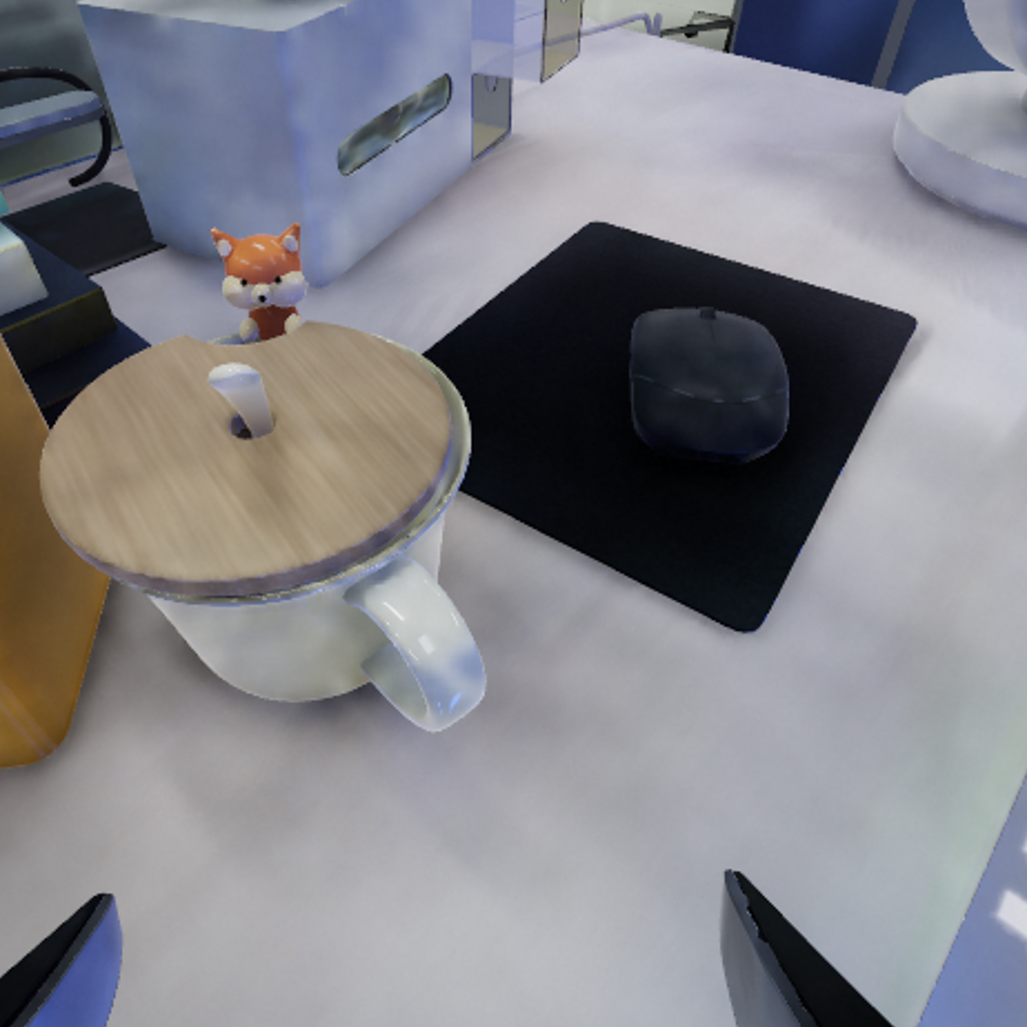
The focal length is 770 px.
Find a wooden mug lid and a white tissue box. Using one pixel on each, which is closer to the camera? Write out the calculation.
Wooden mug lid: at (281, 499), depth ≈ 17.7 cm
White tissue box: at (385, 138), depth ≈ 40.5 cm
Depths: 17.7 < 40.5
Closer to the camera: wooden mug lid
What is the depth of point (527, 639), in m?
0.243
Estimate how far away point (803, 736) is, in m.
0.219
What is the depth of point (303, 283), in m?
0.230
